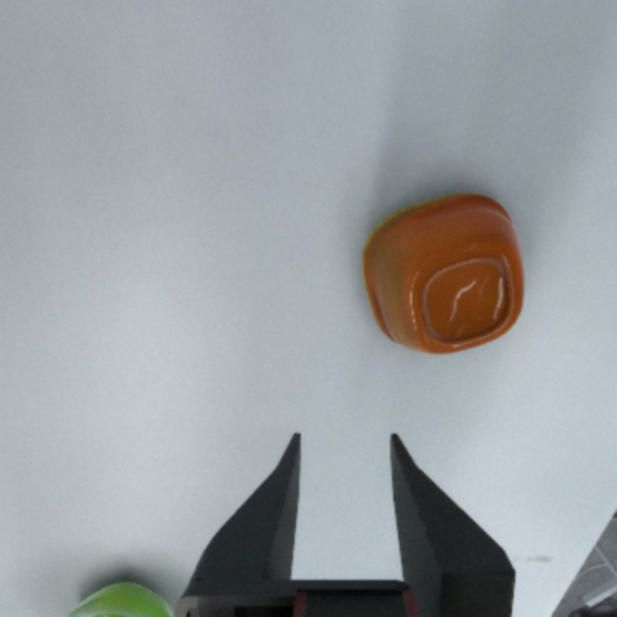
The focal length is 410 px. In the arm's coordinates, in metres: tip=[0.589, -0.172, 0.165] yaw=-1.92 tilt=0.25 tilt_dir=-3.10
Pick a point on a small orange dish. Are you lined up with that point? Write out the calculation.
Small orange dish: at (424, 304)
Spot straight below the gripper: (327, 349)
Error right in the picture: about 0.049 m
Error up in the picture: about 0.053 m
Picture right, in the arm's axes = (cos(yaw), sin(yaw)) = (cos(-1.92), sin(-1.92)) = (-0.342, -0.940)
Picture up, in the arm's axes = (-sin(yaw), cos(yaw)) = (0.940, -0.342)
Move = error right * picture right + error up * picture up = 0.049 * (-0.342, -0.940) + 0.053 * (0.940, -0.342) = (0.033, -0.064) m
Target = tip + move = (0.589, -0.172) + (0.033, -0.064) = (0.622, -0.236) m
Distance to move = sqrt(0.033^2 + (-0.064)^2) = 0.072 m
Lined up (within 0.02 m)? 0.072 >= 0.02, so no
